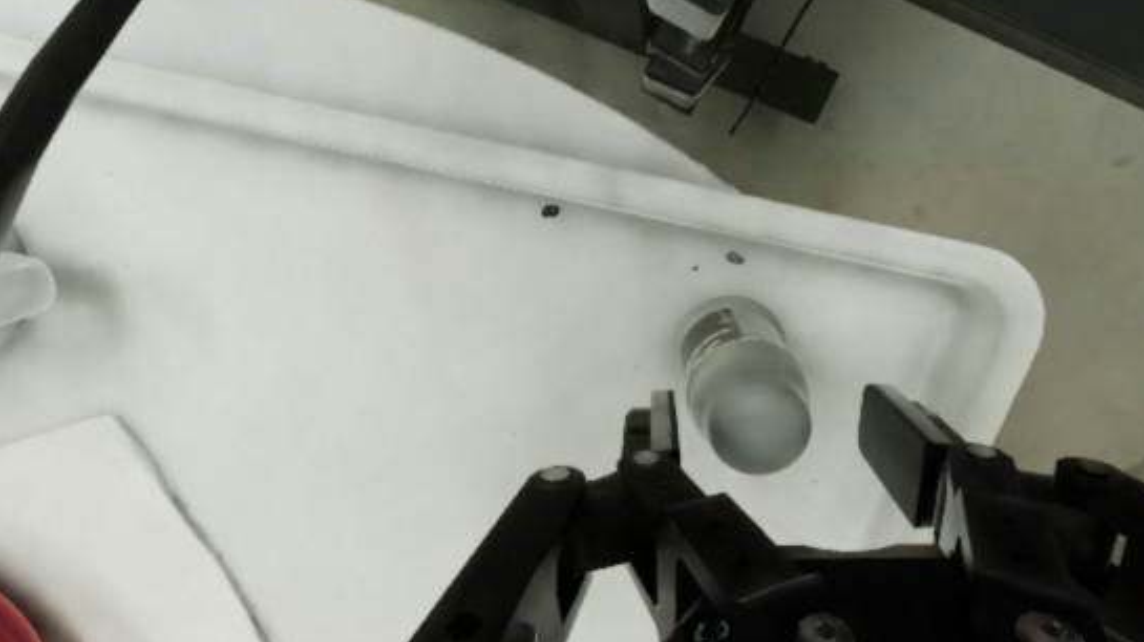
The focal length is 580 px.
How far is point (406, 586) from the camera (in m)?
0.267
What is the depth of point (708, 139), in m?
0.886
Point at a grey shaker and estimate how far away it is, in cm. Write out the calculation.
Pixel: (729, 326)
Opposite edges: (682, 382), (787, 345)
Size in pixels = √((787 − 682)² + (382 − 345)²) = 111 px
True size ≈ 3.8 cm
Distance = focal length × true size / size in pixels = 580 × 3.8 / 111 = 19.9 cm
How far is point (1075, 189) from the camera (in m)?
0.897
